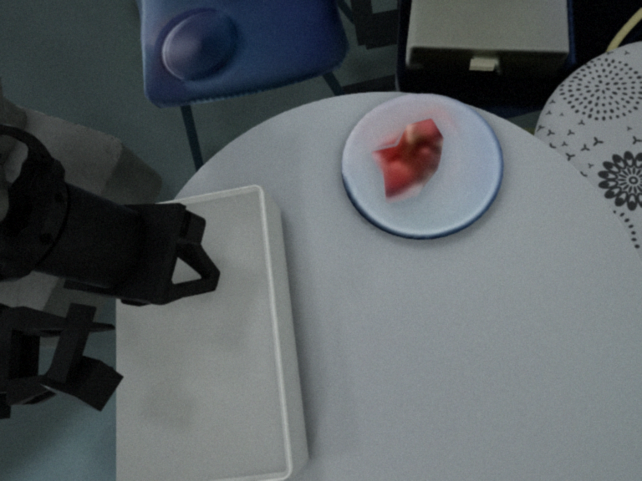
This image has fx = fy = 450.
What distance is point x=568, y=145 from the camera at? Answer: around 624 mm
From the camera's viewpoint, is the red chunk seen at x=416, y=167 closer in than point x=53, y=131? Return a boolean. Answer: true
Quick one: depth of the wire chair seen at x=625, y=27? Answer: around 683 mm
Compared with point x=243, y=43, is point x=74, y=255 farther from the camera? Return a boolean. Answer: false
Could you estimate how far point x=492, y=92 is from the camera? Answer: around 730 mm
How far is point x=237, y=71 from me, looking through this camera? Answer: around 852 mm
